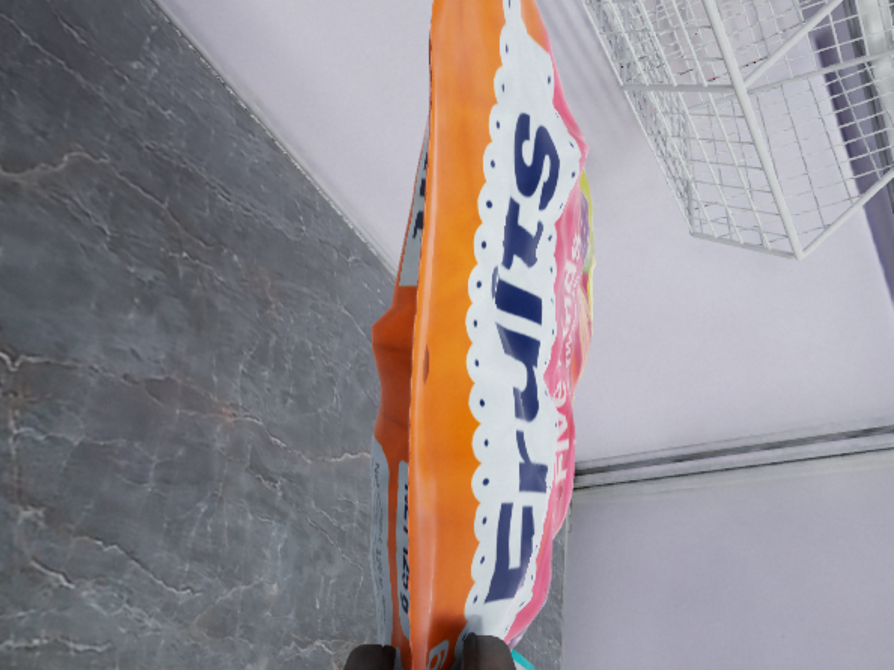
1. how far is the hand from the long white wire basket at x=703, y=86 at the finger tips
roughly 27.7 cm
